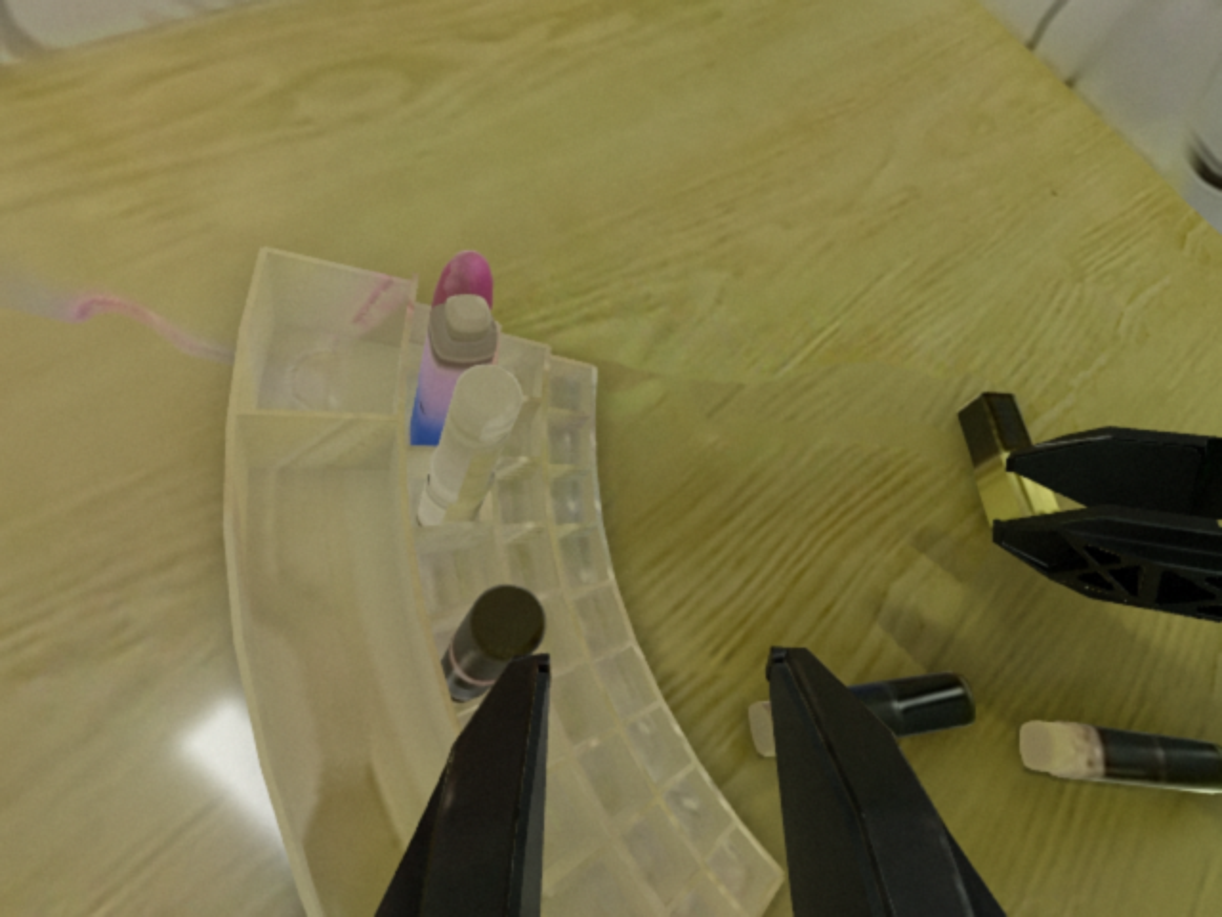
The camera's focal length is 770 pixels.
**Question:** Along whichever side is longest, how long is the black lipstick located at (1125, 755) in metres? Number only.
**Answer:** 0.057

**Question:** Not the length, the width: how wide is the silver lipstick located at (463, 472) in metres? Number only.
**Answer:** 0.016

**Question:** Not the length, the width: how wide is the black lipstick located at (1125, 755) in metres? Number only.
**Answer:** 0.021

